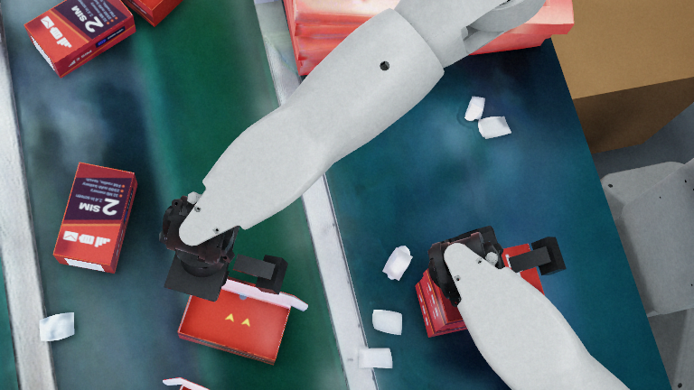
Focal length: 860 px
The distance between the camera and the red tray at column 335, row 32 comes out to 1.29 metres.
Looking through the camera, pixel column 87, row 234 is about 1.22 metres away.
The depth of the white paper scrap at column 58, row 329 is 1.22 metres.
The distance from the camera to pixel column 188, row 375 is 1.23 metres.
